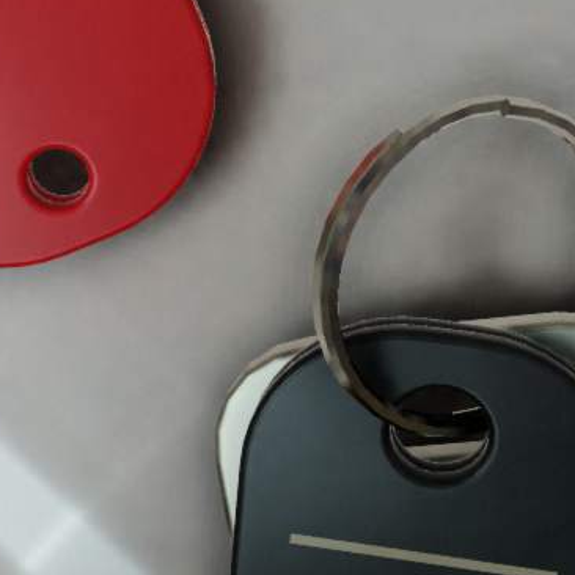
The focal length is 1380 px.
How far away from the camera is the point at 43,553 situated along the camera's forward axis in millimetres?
89

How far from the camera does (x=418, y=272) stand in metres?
0.082

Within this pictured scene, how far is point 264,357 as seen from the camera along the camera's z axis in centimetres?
7.9

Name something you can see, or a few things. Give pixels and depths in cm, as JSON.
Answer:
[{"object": "black key tag", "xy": [544, 542], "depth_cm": 7.6}]

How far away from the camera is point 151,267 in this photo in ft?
0.272

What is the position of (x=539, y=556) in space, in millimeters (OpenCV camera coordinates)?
(14, 15, 76)

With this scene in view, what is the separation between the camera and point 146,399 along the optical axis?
85 mm

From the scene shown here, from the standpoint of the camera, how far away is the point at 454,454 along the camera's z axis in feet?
0.257

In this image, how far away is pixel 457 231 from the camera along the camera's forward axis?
0.267 ft

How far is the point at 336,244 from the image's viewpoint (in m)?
0.069

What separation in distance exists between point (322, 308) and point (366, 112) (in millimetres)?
15

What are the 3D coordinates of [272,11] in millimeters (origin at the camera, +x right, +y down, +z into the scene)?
(-1, -16, 79)

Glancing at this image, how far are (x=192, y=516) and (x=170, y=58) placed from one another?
0.030m

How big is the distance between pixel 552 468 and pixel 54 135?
3.3cm

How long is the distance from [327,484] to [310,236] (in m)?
0.015
